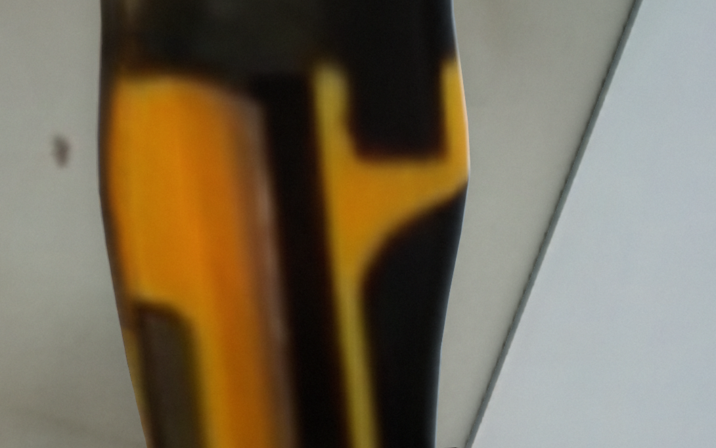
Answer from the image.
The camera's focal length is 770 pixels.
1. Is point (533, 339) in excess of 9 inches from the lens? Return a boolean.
False
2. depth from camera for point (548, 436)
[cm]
16.6 centimeters.
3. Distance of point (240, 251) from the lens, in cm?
8.2 centimeters.
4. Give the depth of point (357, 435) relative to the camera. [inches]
3.5 inches.
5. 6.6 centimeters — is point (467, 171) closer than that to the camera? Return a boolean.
False
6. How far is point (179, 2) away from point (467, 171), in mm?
35 millimeters.
